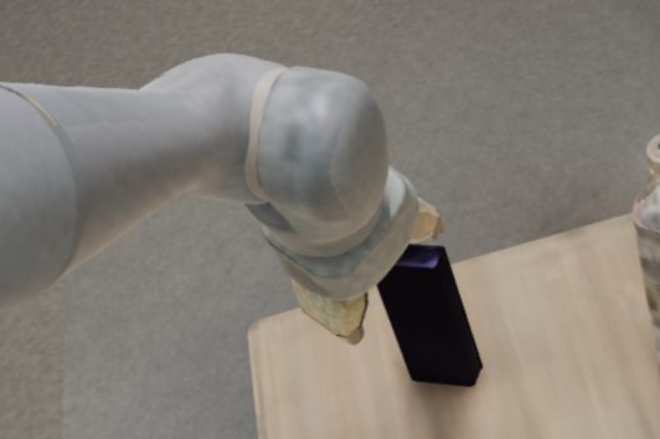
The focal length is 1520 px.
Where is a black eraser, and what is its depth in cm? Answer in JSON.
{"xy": [424, 347], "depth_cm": 121.4}
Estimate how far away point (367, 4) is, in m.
2.530
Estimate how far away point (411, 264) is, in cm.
115.1
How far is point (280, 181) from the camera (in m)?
0.808
